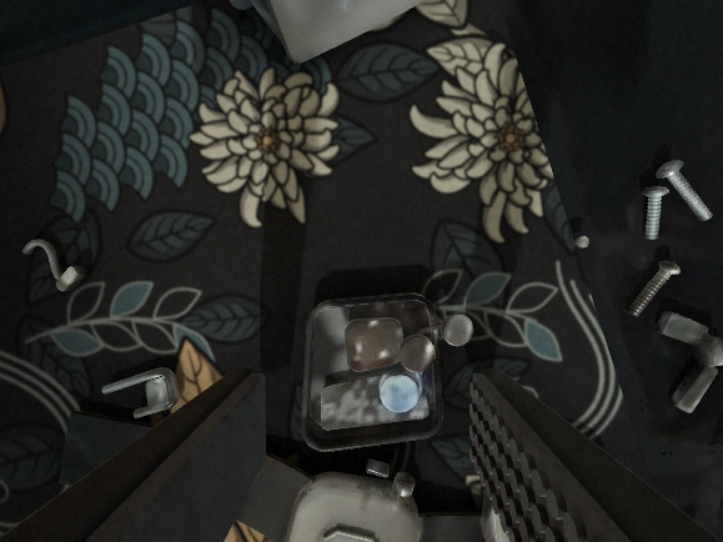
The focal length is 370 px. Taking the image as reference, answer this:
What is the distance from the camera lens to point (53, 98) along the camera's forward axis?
3.87 inches

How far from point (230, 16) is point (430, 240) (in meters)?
0.077

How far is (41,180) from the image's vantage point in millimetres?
100

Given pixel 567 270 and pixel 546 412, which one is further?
pixel 567 270

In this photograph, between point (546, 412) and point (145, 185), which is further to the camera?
point (145, 185)

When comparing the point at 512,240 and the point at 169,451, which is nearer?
the point at 169,451

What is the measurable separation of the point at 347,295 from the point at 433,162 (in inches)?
1.63

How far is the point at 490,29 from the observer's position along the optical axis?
0.093m

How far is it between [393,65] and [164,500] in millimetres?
100

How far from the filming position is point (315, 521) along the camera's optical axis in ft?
0.305

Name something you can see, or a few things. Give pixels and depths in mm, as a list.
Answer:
- small square case (360, 397): 93 mm
- silver screw (664, 269): 94 mm
- small grey hardware (684, 327): 94 mm
- small metal clasp (157, 390): 98 mm

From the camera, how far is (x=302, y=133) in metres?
0.097

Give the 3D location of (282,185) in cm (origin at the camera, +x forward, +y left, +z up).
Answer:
(9.8, 2.0, 2.2)

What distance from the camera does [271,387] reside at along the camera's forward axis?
101 mm

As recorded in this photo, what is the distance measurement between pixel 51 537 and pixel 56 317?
0.085 meters

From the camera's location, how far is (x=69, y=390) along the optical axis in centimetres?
10.3

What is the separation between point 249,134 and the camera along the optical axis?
9.7cm

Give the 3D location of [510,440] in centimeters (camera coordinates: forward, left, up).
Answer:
(5.9, -2.4, -2.7)
